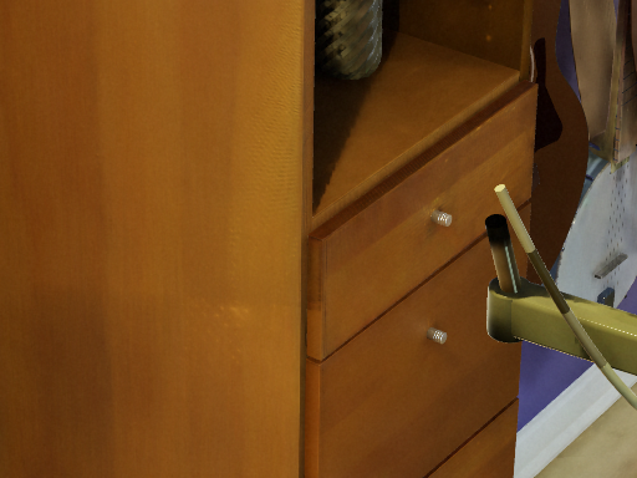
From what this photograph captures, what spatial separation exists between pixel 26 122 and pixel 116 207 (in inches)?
4.49

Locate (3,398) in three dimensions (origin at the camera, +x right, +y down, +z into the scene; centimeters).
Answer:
(-30.6, 15.5, 246.4)

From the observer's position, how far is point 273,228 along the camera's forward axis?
214.7 centimetres

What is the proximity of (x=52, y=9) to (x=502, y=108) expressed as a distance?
0.429m

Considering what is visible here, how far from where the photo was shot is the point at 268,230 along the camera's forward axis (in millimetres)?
2152

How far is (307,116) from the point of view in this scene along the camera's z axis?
2.079 meters

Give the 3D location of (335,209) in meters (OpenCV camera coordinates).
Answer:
(0.014, -0.025, 2.165)

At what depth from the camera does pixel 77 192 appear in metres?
2.274

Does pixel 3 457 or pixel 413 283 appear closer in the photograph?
pixel 413 283

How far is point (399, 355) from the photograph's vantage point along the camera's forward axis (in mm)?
2314

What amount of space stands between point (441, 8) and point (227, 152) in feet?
1.152

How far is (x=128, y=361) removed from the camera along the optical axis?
233.0cm

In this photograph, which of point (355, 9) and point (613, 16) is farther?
point (613, 16)

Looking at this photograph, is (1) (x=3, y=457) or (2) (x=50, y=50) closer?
(2) (x=50, y=50)

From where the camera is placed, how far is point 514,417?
256.3 centimetres

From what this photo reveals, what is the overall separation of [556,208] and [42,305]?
922 mm

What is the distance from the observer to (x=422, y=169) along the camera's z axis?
2.238m
